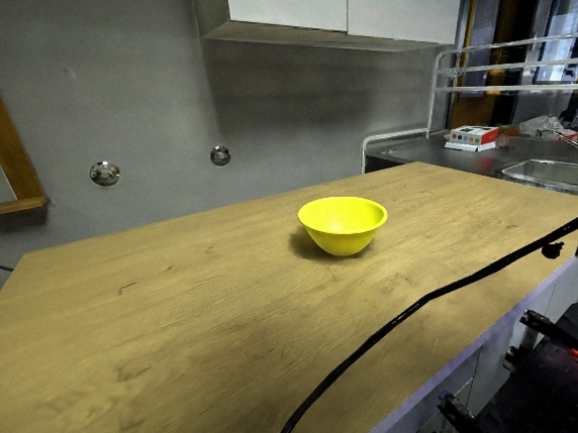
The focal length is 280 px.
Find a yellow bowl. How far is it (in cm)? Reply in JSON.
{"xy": [357, 227], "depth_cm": 59.3}
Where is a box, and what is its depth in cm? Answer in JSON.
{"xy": [472, 147], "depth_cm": 136.7}
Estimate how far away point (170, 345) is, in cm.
35.0
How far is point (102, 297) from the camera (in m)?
0.440
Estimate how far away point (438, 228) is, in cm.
61.9
